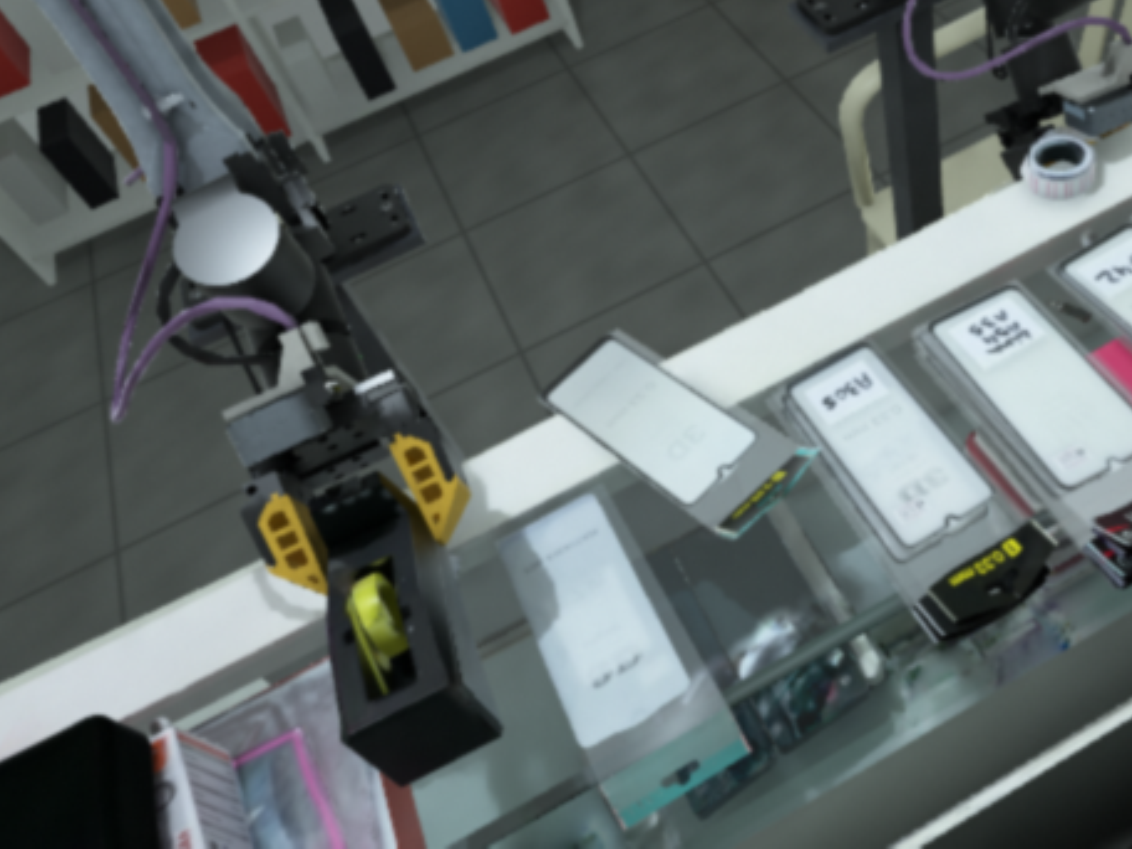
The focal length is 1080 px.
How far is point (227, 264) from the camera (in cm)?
57.7
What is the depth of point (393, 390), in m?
0.62
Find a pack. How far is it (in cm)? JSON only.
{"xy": [1130, 443], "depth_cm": 67.1}
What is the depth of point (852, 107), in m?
1.71
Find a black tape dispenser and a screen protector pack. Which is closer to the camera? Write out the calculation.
Black tape dispenser: at (393, 733), depth ≈ 50.9 cm
Screen protector pack: at (624, 403), depth ≈ 78.1 cm
Compare the depths: 50.9 < 78.1
Answer: black tape dispenser
